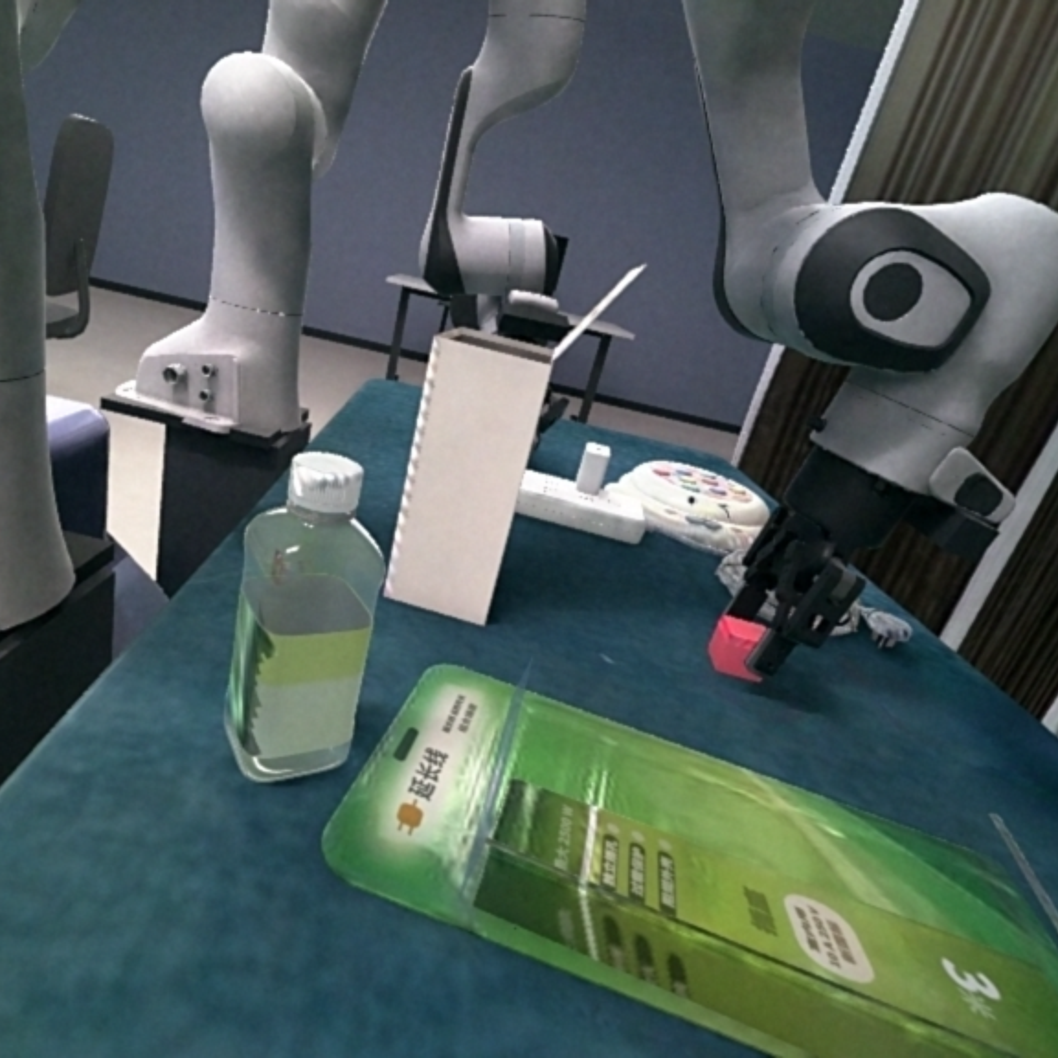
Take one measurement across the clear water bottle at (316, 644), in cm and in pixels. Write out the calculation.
Actual size ≈ 6.5 cm
Opposite edges: (235, 635), (366, 651)
Size in pixels = √((366 - 235)² + (651 - 635)²) = 132 px
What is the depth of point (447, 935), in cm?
29.1
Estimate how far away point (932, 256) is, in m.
0.392
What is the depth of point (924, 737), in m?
0.531
